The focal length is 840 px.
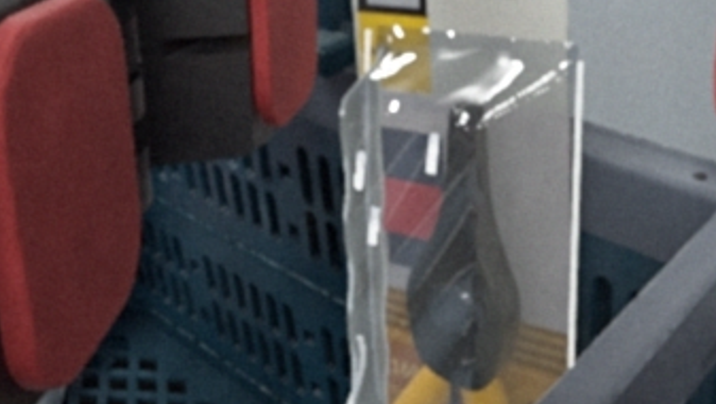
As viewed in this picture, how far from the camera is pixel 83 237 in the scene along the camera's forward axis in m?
0.087

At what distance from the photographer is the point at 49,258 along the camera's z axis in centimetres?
8.0

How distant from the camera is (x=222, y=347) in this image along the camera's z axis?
34.4 centimetres

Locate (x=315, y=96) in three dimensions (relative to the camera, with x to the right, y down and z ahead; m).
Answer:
(-0.011, -0.028, 0.227)

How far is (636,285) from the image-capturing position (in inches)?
6.82

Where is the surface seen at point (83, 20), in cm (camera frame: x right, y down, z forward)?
(-2.5, -1.7, 8.3)

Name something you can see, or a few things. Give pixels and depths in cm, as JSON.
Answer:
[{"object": "yellow handled pliers", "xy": [430, 245], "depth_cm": 16.3}]

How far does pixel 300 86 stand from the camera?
156 millimetres

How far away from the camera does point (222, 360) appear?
34.7 centimetres

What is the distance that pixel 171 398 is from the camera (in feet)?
1.144

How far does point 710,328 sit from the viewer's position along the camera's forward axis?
0.429 ft

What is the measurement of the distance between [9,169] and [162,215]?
10.46 inches
